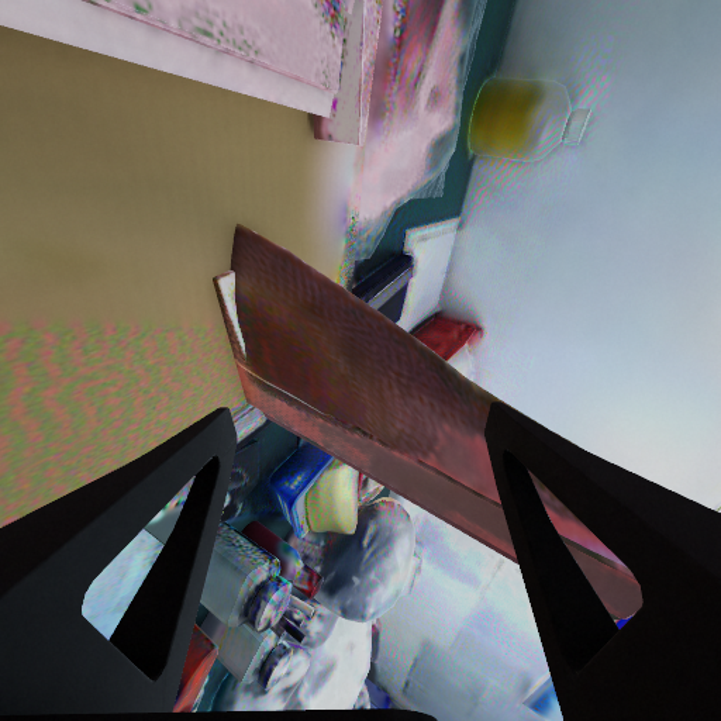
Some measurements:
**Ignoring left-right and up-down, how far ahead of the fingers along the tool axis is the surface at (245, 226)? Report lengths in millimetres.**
156

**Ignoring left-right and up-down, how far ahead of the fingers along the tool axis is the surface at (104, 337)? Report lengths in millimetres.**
72

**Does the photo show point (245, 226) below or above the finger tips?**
above

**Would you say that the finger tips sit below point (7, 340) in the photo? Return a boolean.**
true

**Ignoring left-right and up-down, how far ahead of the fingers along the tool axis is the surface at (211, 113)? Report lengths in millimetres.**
143

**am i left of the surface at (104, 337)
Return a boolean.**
false

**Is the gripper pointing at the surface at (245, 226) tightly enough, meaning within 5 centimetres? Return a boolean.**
false

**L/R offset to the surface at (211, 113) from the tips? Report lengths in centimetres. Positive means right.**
-7.7

